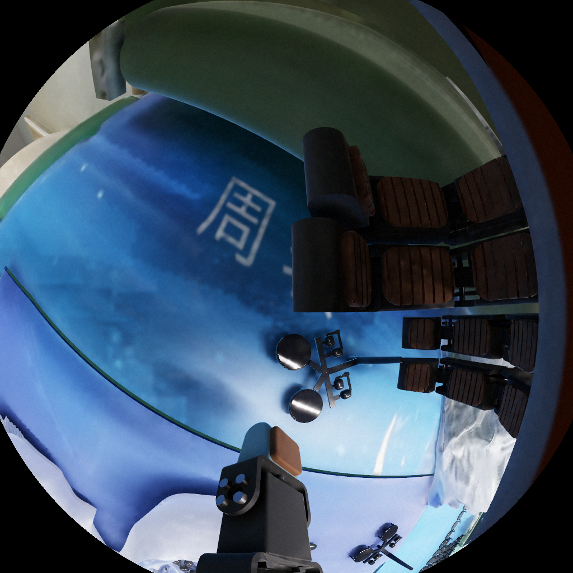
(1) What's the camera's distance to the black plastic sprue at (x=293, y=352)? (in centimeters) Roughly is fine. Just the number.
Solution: 13
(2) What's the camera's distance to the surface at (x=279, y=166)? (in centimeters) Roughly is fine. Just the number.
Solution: 18
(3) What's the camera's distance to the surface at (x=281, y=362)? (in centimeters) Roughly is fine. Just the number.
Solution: 12
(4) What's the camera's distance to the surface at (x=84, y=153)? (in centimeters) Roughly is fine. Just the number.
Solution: 12
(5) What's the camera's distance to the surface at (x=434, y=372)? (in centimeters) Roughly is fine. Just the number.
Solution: 10
